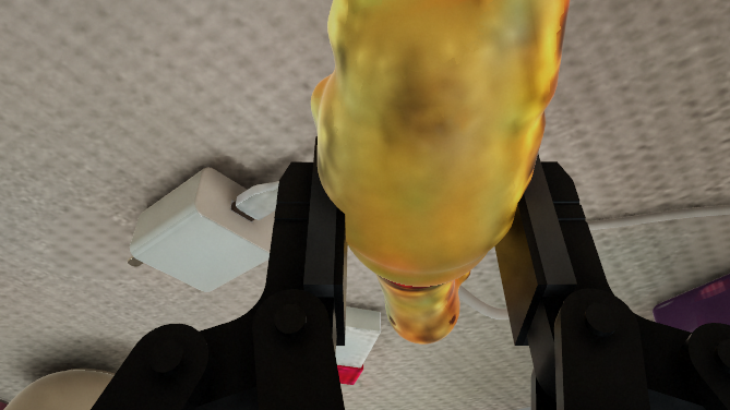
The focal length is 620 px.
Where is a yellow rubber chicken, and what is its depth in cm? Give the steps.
Position in the image: (464, 56)
Edge pixels: (329, 37), (556, 86)
Size in pixels = √((556 - 329)² + (86 - 37)²) = 232 px
Real size ≈ 3.8 cm
Depth = focal length × real size / size in pixels = 620 × 3.8 / 232 = 10.2 cm
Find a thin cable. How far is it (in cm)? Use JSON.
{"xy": [597, 224], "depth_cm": 30.7}
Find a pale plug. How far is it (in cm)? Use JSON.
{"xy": [266, 195], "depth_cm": 27.2}
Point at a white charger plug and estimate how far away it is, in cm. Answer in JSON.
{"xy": [182, 242], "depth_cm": 27.9}
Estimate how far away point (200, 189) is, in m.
0.272
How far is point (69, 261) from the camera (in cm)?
34.2
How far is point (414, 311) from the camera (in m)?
0.159
